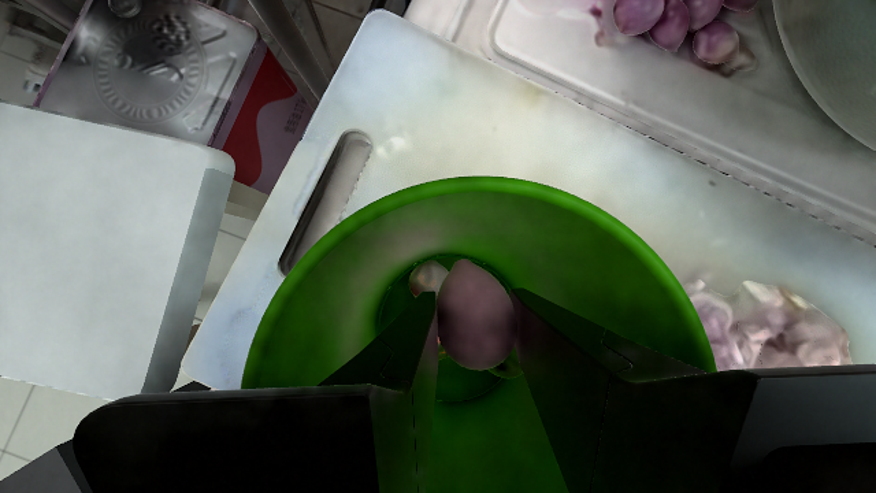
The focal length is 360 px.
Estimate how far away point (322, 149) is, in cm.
18.7
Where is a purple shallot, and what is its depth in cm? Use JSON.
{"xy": [466, 334], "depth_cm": 9.2}
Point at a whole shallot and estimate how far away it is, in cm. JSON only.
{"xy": [712, 36], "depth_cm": 19.7}
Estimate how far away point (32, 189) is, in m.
0.390
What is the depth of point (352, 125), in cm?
18.8
